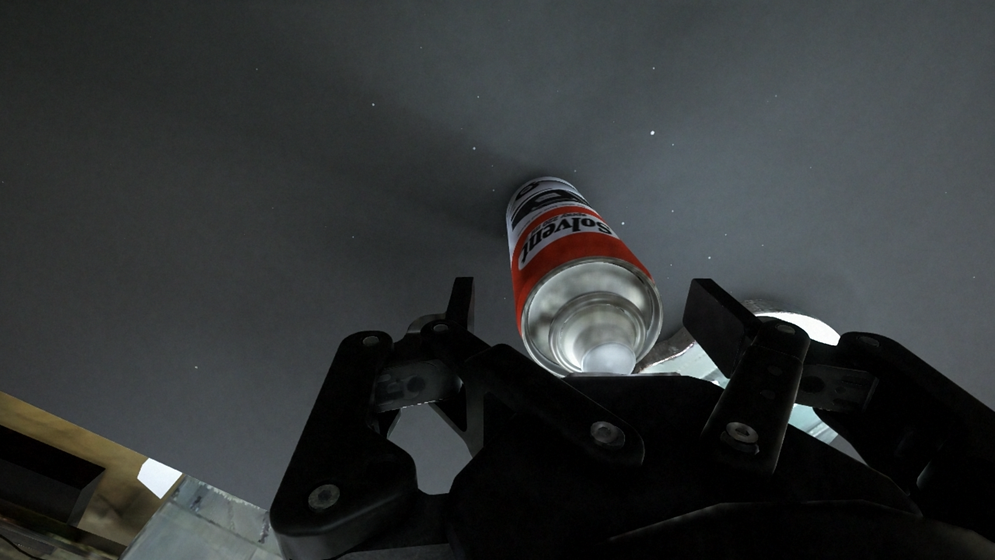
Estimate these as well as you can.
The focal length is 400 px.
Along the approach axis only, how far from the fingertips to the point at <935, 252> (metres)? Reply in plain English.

The forward distance from the fingertips along the tool axis to the point at <935, 252> is 0.109 metres.

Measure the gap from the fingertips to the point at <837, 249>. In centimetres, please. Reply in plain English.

Measured from the fingertips, the point at <837, 249> is 23.6 centimetres away.

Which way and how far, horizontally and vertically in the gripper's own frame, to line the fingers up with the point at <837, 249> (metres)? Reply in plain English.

To center the point at <837, 249> on the tool axis, the gripper moves 0.208 metres to the right and 0.024 metres down.

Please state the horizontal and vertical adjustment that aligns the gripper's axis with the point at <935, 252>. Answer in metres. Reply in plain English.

In the gripper's own frame, pointing the fingers straight at the point at <935, 252> calls for a shift of 0.279 metres to the right and 0.026 metres down.

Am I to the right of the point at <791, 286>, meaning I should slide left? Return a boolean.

false

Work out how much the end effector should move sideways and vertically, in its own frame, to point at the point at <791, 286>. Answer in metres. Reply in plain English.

The sideways and vertical offset from the gripper's axis to the point at <791, 286> is 0.185 metres to the right and 0.053 metres down.

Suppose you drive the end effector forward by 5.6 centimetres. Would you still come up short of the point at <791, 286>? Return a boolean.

true

